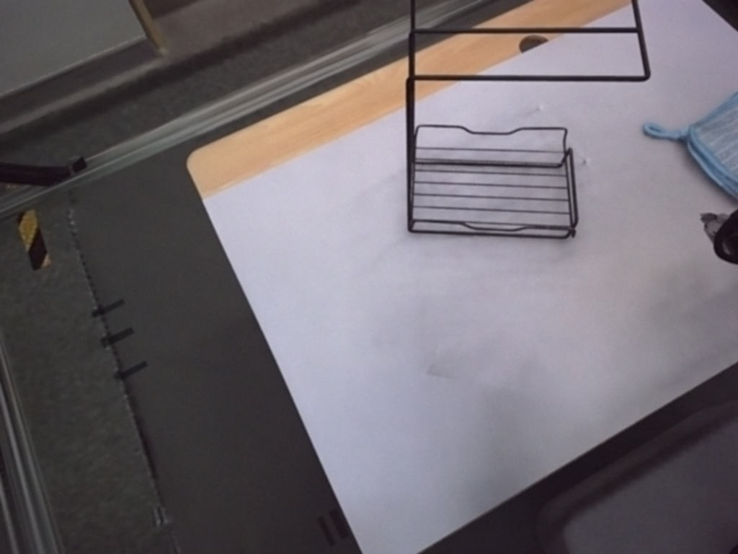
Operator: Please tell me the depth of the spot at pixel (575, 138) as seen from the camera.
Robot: Approximately 72 cm
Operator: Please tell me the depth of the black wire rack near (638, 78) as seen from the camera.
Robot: Approximately 42 cm
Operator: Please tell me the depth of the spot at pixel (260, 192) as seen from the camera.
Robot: Approximately 71 cm
